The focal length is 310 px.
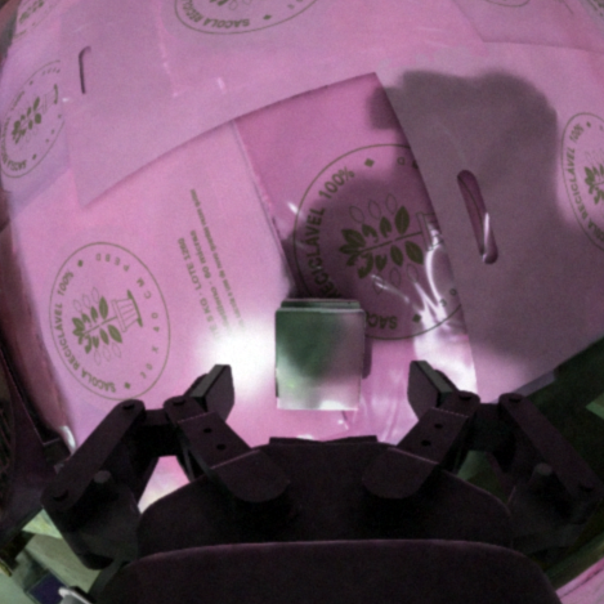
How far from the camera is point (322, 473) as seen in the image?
66 millimetres

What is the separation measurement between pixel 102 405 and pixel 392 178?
345 mm

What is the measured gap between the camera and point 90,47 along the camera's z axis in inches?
8.04

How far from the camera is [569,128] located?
0.625 ft

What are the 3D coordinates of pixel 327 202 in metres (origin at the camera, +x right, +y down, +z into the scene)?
(0.019, -0.075, 0.225)

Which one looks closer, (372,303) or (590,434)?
(372,303)

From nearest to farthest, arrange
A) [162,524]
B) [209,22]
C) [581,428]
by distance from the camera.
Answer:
1. [162,524]
2. [209,22]
3. [581,428]

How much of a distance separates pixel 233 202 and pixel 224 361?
12.6 cm

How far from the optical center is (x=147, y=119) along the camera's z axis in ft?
0.712

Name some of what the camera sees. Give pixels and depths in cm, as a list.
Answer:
- pink bag (540, 316): 22.3 cm
- block (320, 341): 20.3 cm

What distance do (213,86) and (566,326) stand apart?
1.266 feet

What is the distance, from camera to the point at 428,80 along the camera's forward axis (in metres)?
0.198

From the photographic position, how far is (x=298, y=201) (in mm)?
226

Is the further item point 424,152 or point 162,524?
point 424,152

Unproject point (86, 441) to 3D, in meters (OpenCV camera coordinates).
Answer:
(-0.065, 0.041, 0.071)

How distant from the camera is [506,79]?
190mm

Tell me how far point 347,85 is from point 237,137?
0.098 meters

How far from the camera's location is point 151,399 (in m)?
0.258
